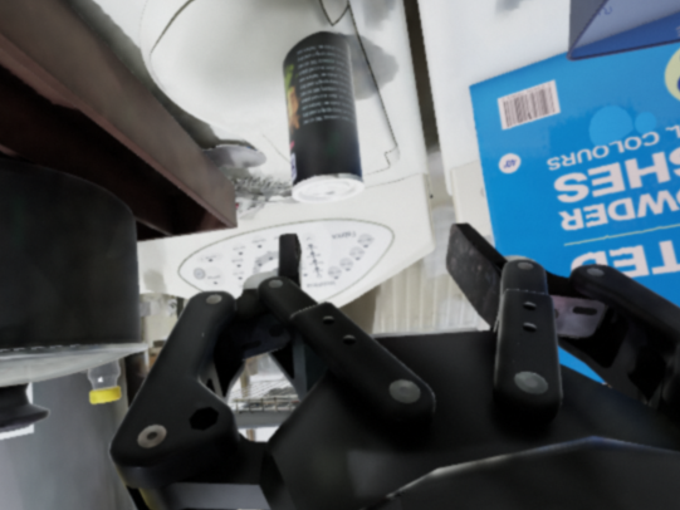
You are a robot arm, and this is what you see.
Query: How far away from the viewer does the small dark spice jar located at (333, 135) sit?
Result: 22.8 centimeters
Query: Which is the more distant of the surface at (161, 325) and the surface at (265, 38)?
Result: The surface at (161, 325)
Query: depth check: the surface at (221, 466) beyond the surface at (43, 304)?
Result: No
